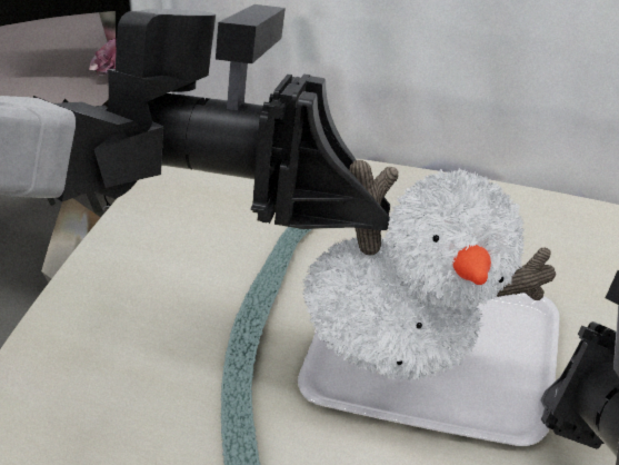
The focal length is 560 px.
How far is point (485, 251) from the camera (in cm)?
38.3
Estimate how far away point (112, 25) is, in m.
1.126
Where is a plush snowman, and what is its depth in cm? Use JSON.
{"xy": [466, 220], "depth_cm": 38.4}
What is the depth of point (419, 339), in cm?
43.8
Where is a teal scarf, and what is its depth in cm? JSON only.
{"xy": [252, 323], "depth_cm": 61.9}
